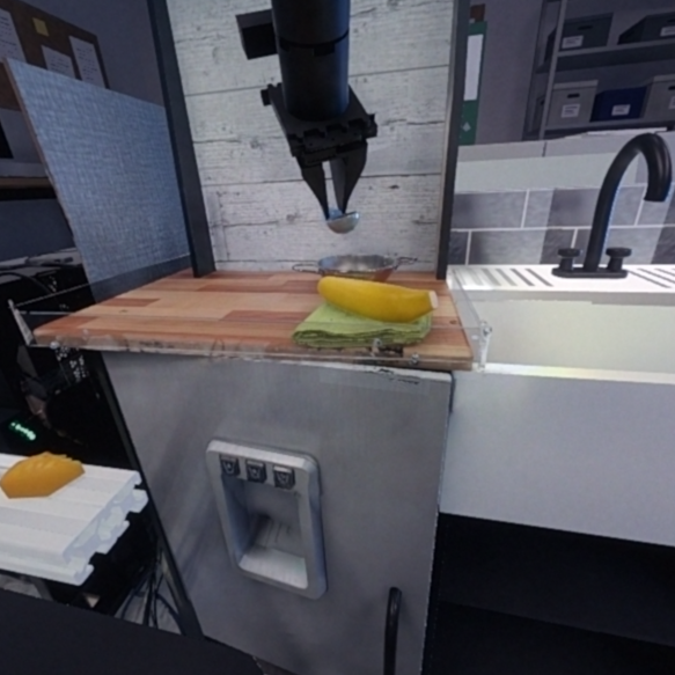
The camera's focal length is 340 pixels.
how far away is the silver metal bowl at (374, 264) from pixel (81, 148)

Roughly 379 millimeters.

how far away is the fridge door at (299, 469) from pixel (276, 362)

Roughly 94 millimeters.

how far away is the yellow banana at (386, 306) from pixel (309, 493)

Roughly 174 millimeters.

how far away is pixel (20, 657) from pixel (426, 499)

Roughly 240 millimeters.

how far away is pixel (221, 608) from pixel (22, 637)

Roughly 457 millimeters.

